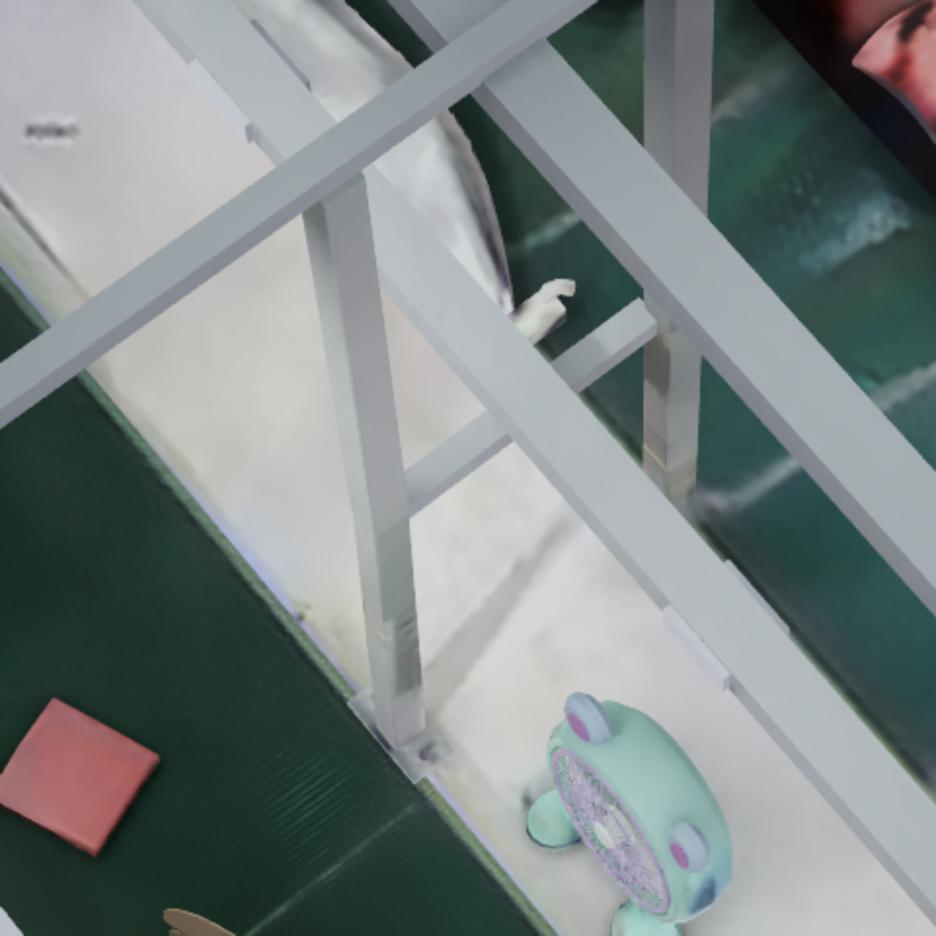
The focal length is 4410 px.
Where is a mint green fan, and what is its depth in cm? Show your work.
Position in the image: (595, 779)
Edges: (552, 729), (703, 911)
Size in the image = sqrt((703 - 552)**2 + (911 - 729)**2) = 236 px
Real size ~ 23.5 cm
Distance = focal length * real size / size in the image = 4410 * 23.5 / 236 = 439.1 cm
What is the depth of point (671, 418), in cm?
426.7
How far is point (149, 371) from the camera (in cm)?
470.2
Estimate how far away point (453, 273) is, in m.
4.042
